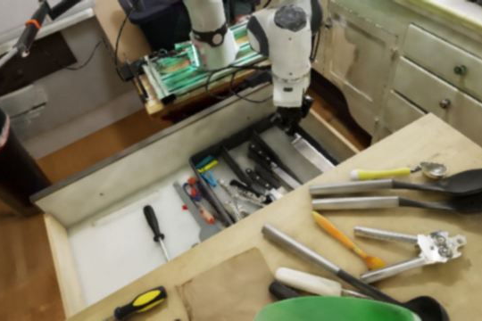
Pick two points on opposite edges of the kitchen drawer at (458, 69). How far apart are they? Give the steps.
Real size: about 10.3 cm
Endpoints: (452, 80), (468, 52)
Size in pixels = sqrt((468 - 452)^2 + (80 - 52)^2) = 32 px
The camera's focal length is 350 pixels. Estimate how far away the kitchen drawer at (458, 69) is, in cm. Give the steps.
Distance = focal length * real size / size in pixels = 350 * 10.3 / 32 = 112.7 cm
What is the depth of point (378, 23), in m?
1.329
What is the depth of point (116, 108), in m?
2.236
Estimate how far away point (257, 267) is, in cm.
64.5
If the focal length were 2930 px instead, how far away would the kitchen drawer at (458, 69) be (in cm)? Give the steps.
Distance = focal length * real size / size in pixels = 2930 * 10.3 / 32 = 943.1 cm
